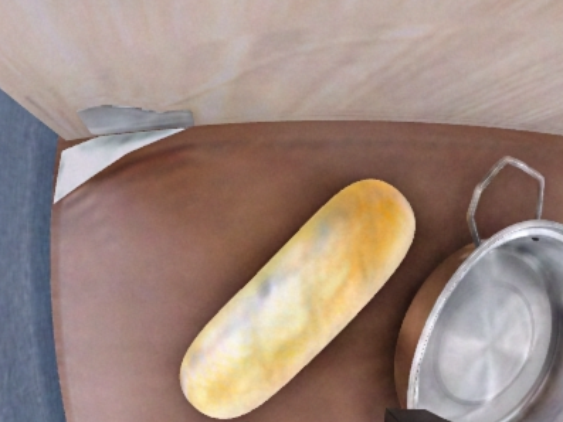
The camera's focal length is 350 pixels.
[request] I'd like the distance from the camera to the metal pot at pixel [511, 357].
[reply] about 12.2 centimeters
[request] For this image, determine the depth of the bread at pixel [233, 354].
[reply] about 9.7 centimeters
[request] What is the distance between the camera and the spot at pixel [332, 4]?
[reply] about 6.3 centimeters
